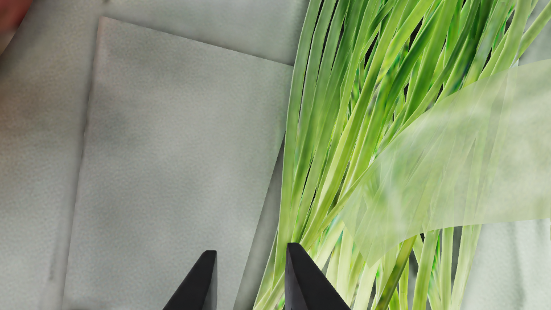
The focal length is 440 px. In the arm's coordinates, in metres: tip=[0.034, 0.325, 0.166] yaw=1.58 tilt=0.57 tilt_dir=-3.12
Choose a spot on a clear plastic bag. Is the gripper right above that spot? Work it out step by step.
Clear plastic bag: at (426, 166)
Where the gripper would land: (250, 214)
Offset right in the image ≈ 0.057 m
Offset up in the image ≈ 0.026 m
Image right, in the arm's axes = (cos(yaw), sin(yaw)) = (cos(1.58), sin(1.58)) = (-0.009, 1.000)
Image up, in the arm's axes = (-sin(yaw), cos(yaw)) = (-1.000, -0.009)
Move = offset right × image right + offset up × image up = 0.057 × (-0.009, 1.000) + 0.026 × (-1.000, -0.009) = (-0.027, 0.057) m
New position = tip + move = (0.034, 0.325) + (-0.027, 0.057) = (0.007, 0.382) m
Length of the move = √((-0.027)² + 0.057²) = 0.063 m
Lined up (within 0.02 m)? 0.063 ≥ 0.02, so no
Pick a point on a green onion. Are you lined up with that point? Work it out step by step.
Green onion: at (316, 222)
Where the gripper would land: (250, 214)
Offset right in the image ≈ 0.029 m
Offset up in the image ≈ 0.003 m
Image right, in the arm's axes = (cos(yaw), sin(yaw)) = (cos(1.58), sin(1.58)) = (-0.009, 1.000)
Image up, in the arm's axes = (-sin(yaw), cos(yaw)) = (-1.000, -0.009)
Move = offset right × image right + offset up × image up = 0.029 × (-0.009, 1.000) + 0.003 × (-1.000, -0.009) = (-0.003, 0.029) m
New position = tip + move = (0.034, 0.325) + (-0.003, 0.029) = (0.031, 0.354) m
Length of the move = √((-0.003)² + 0.029²) = 0.029 m
Lined up (within 0.02 m)? 0.029 ≥ 0.02, so no
